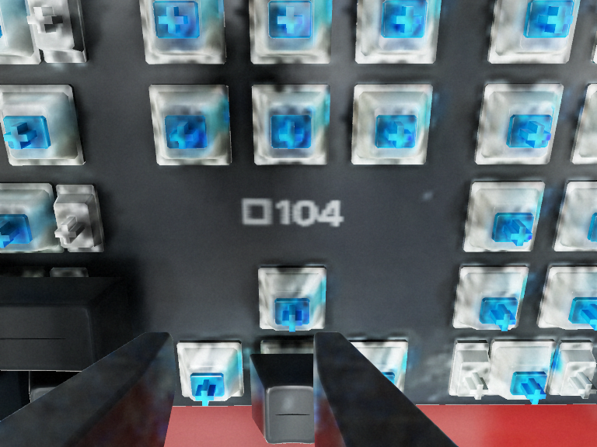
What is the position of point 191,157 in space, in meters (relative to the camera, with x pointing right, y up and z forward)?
(-0.020, 0.012, 0.098)

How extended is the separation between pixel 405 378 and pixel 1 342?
8.7 centimetres

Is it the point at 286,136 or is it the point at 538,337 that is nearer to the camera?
the point at 286,136

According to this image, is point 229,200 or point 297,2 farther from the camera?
point 229,200

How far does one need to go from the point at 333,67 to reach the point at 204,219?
0.131 ft

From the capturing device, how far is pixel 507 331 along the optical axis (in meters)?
0.120

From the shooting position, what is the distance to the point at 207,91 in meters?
0.098

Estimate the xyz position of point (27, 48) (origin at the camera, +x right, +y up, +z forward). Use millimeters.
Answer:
(-48, 31, 94)

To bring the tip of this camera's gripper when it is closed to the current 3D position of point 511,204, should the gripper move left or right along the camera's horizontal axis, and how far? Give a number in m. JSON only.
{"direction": "right", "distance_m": 0.050}

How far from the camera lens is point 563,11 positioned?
8.4 centimetres

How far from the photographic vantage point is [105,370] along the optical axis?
0.068 metres

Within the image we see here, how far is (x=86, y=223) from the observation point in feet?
0.342

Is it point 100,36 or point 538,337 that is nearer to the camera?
point 100,36

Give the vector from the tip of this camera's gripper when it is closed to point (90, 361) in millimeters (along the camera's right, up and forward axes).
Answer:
(-31, -4, 16)

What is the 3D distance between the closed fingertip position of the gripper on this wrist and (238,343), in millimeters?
35

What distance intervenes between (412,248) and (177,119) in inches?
2.15

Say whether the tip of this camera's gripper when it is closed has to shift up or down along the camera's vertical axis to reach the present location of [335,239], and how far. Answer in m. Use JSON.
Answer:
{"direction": "up", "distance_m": 0.019}

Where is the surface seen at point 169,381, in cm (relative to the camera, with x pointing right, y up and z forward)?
(-2.0, -2.4, 8.1)

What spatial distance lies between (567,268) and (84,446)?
10.0 centimetres

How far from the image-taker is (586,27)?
0.095 m

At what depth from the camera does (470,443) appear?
5.82 inches

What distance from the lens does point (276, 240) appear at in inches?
4.37

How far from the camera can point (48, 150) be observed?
0.320 feet

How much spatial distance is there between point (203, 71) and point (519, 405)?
119 millimetres

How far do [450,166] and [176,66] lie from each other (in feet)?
0.184
